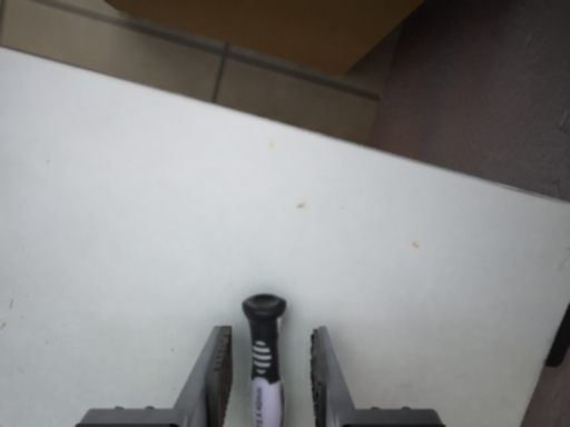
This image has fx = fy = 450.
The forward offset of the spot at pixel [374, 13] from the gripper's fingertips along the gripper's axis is 291 millimetres.
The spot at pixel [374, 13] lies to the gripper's right.
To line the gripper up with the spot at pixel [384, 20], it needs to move 104 millimetres right.
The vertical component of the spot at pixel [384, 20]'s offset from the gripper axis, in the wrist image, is 194 millimetres up.
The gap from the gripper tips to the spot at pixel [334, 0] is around 359 millimetres.
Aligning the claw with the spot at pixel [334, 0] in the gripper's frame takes 53 millimetres right and 209 millimetres up.
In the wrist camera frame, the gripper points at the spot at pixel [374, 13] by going up.
